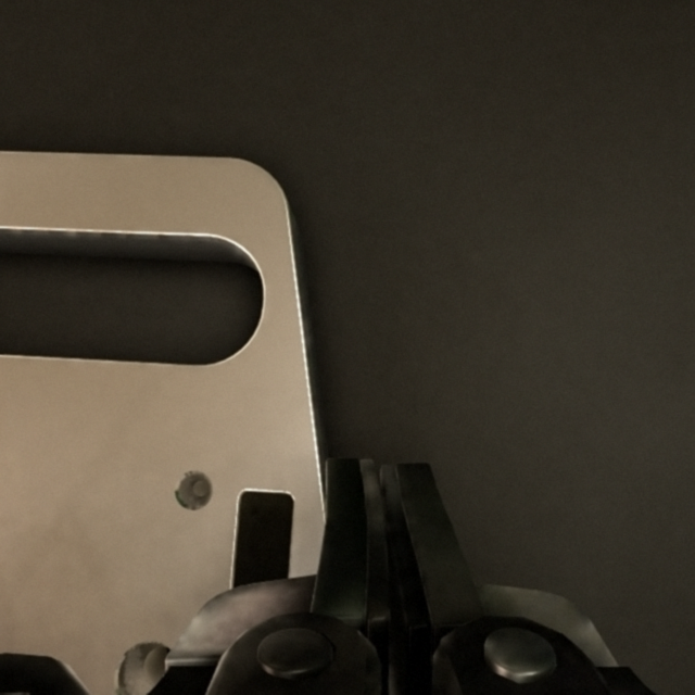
Depth comparison between the spot at 407,127 and the spot at 252,434: which is farther?
spot at 407,127

The spot at 131,503 — depth in cm? Roughly is fine. Just the number.
13

The spot at 124,128 closer than 10cm to the lens?
No.

Where along the depth axis is the spot at 437,365, counting from the camera in cm? Roughly is fine. Just the number.
15

